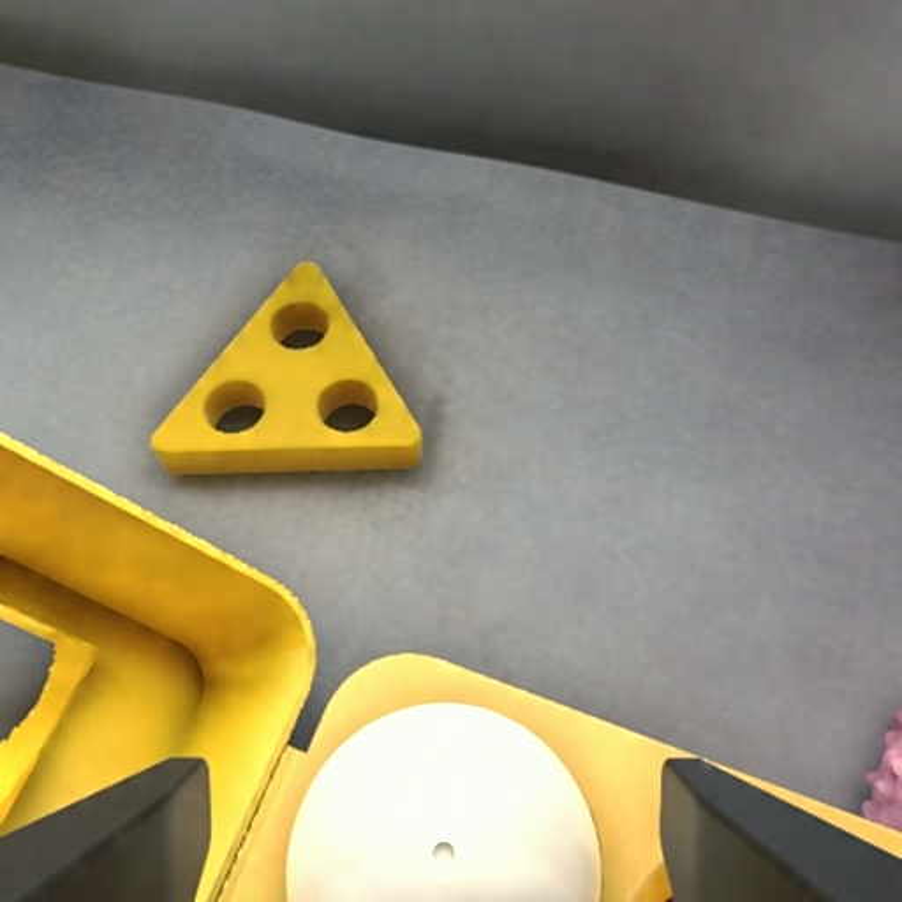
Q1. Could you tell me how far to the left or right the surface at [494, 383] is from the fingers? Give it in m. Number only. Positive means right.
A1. 0.011

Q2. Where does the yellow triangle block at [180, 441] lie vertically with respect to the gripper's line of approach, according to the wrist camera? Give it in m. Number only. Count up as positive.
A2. 0.032

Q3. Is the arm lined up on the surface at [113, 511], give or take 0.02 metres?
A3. no

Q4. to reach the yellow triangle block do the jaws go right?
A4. no

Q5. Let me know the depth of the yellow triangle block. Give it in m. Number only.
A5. 0.169

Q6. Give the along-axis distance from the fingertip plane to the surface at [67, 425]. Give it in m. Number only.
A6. 0.087

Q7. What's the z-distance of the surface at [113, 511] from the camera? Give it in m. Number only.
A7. 0.125

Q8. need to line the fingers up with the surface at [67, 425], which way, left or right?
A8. left

